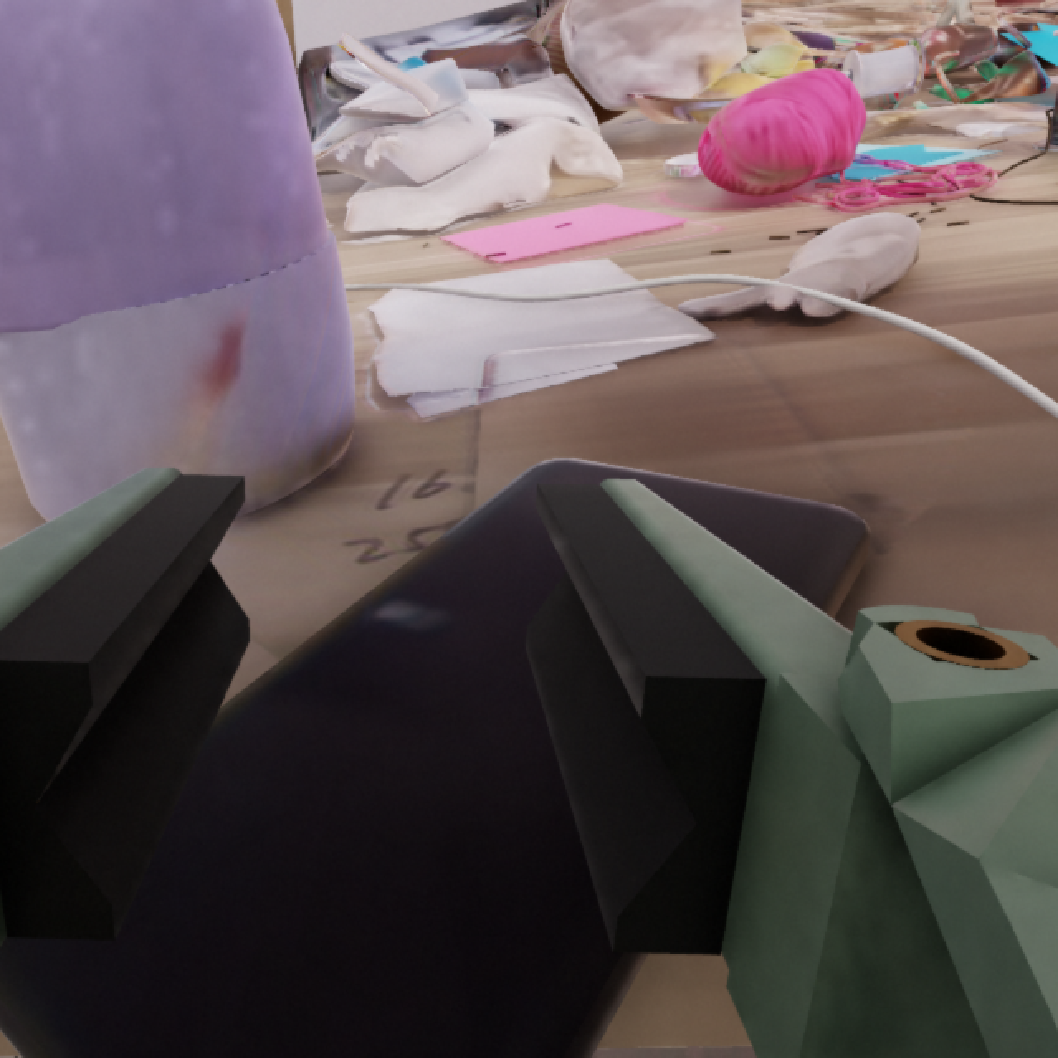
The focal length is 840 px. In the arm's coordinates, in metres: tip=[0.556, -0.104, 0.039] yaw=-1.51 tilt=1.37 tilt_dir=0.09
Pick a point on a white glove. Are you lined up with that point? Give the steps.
White glove: at (858, 247)
Going straight down, the gripper lands at: (433, 806)
Error right in the image ≈ 0.167 m
Error up in the image ≈ 0.241 m
Image right, in the arm's axes = (cos(yaw), sin(yaw)) = (cos(-1.51), sin(-1.51)) = (0.061, -0.998)
Image up, in the arm's axes = (-sin(yaw), cos(yaw)) = (0.998, 0.061)
Move = error right × image right + error up × image up = 0.167 × (0.061, -0.998) + 0.241 × (0.998, 0.061) = (0.251, -0.152) m
New position = tip + move = (0.556, -0.104) + (0.251, -0.152) = (0.807, -0.256) m
Distance to move = √(0.251² + (-0.152)²) = 0.293 m
Lined up (within 0.02 m)? 0.293 ≥ 0.02, so no
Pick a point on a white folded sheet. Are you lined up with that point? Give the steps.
White folded sheet: at (561, 346)
Going straight down, the gripper lands at: (433, 806)
Error right in the image ≈ 0.050 m
Error up in the image ≈ 0.215 m
Image right, in the arm's axes = (cos(yaw), sin(yaw)) = (cos(-1.51), sin(-1.51)) = (0.061, -0.998)
Image up, in the arm's axes = (-sin(yaw), cos(yaw)) = (0.998, 0.061)
Move = error right × image right + error up × image up = 0.050 × (0.061, -0.998) + 0.215 × (0.998, 0.061) = (0.218, -0.037) m
New position = tip + move = (0.556, -0.104) + (0.218, -0.037) = (0.774, -0.141) m
Distance to move = √(0.218² + (-0.037)²) = 0.221 m
Lined up (within 0.02 m)? 0.221 ≥ 0.02, so no
